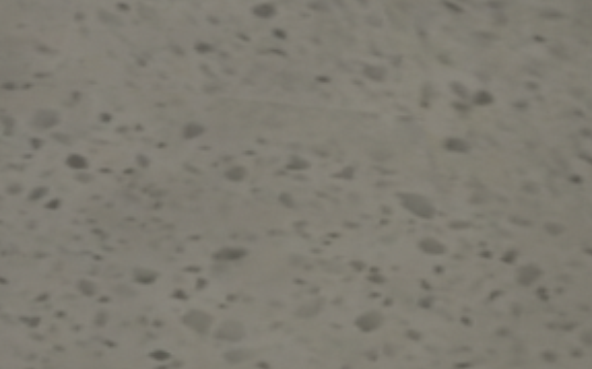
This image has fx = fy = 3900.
Pixel (442, 351) appears at a camera distance of sixty-five centimetres.
The segment joining pixel (79, 73) and pixel (27, 236) has a length of four centimetres.
The estimated depth of pixel (79, 73) from the camera is seventy centimetres.
